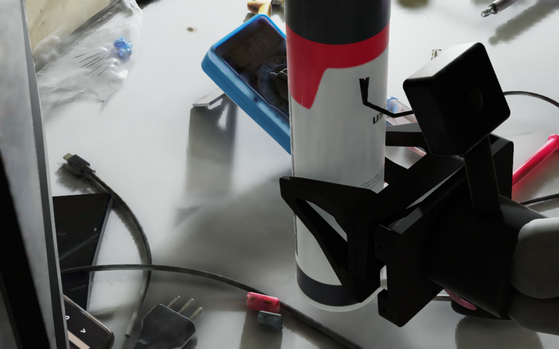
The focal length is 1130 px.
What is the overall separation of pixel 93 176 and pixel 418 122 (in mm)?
386

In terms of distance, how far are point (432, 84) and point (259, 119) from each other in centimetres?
35.0

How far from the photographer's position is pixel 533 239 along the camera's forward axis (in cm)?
54.6

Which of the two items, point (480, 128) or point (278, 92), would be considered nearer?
point (480, 128)

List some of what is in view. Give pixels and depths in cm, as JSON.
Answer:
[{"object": "black usb cable", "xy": [85, 168], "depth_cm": 86.6}, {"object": "small black block", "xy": [267, 321], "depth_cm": 74.8}, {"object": "small red block", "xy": [253, 297], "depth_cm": 75.8}, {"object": "clear plastic bag", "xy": [93, 38], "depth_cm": 96.0}]

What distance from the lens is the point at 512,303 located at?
22.27 inches

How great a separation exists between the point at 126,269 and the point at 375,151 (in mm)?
244

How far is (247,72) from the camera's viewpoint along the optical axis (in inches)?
33.76

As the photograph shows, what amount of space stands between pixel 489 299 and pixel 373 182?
0.102m

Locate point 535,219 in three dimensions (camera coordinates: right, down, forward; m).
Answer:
(0.127, 0.022, 0.561)

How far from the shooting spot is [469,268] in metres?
0.563

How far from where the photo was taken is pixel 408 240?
0.563m

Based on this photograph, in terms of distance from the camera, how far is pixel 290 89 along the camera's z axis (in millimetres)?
594

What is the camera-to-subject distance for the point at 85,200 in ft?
2.738

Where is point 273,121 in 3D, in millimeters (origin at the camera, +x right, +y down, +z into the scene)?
(-4, -40, 851)

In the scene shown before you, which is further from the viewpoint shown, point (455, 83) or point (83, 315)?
point (83, 315)

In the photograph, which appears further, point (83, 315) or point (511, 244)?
point (83, 315)

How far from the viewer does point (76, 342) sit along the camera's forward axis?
0.724 m
